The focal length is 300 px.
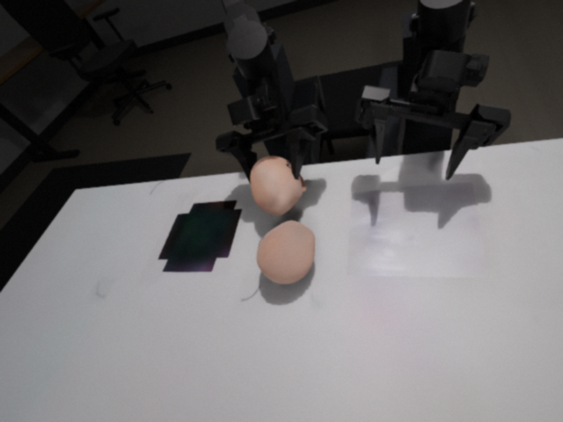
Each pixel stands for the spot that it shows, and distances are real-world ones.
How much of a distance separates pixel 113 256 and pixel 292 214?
1.255ft

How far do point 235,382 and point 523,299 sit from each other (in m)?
0.363

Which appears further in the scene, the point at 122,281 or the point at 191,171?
the point at 191,171

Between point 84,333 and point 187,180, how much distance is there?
1.154ft

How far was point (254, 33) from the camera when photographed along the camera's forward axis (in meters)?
0.414

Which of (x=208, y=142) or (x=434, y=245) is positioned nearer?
(x=434, y=245)

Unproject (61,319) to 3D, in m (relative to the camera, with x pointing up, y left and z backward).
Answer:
(-0.200, 0.406, -0.560)

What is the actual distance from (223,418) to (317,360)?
0.136m

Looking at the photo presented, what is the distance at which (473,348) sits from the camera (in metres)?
0.337

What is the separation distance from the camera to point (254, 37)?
414mm

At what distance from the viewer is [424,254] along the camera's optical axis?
1.370 feet

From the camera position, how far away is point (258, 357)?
1.331 feet

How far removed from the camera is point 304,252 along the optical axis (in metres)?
0.413

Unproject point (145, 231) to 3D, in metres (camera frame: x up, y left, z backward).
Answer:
(-0.043, 0.283, -0.633)

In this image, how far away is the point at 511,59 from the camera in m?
1.676

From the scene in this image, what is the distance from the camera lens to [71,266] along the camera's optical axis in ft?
2.103

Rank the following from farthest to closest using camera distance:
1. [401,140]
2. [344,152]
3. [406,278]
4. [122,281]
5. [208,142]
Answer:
[208,142] → [344,152] → [401,140] → [122,281] → [406,278]
